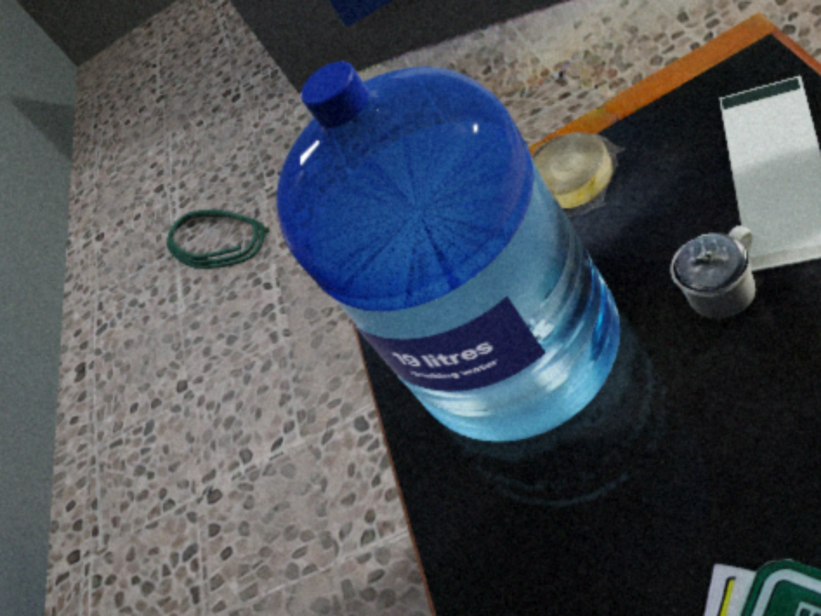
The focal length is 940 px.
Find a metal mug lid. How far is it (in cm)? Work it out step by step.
Location: (722, 261)
Endpoints: (677, 261), (747, 261)
Apparent span = 747 - 677 = 70 px
Physical span: about 7.3 cm
Distance from the camera = focal length * physical span / apparent span = 940 * 7.3 / 70 = 98.0 cm
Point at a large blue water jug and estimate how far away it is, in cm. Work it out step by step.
Location: (511, 351)
Endpoints: (338, 304), (546, 185)
Apparent span = sqrt((546 - 338)^2 + (304 - 185)^2) = 240 px
Physical span: about 24.3 cm
Distance from the camera = focal length * physical span / apparent span = 940 * 24.3 / 240 = 95.2 cm
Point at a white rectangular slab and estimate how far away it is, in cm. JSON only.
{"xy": [762, 160], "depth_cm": 117.0}
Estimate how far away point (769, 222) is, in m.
1.108
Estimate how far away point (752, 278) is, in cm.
105.2
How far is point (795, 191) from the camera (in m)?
1.116
